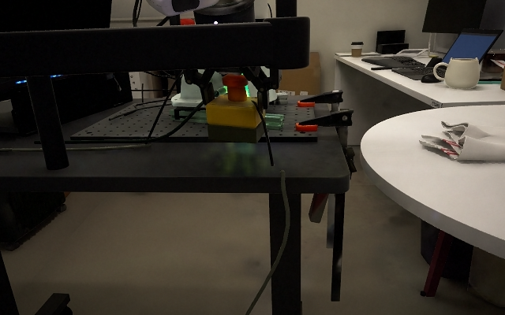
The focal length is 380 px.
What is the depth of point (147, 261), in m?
1.726
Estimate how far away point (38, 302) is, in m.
1.489
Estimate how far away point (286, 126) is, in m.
0.730
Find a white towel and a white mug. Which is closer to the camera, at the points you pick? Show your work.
White towel: pixel (487, 149), depth ≈ 69.3 cm
White mug: pixel (456, 68), depth ≈ 138.6 cm
Compare the depths: 69.3 < 138.6
Closer: white towel
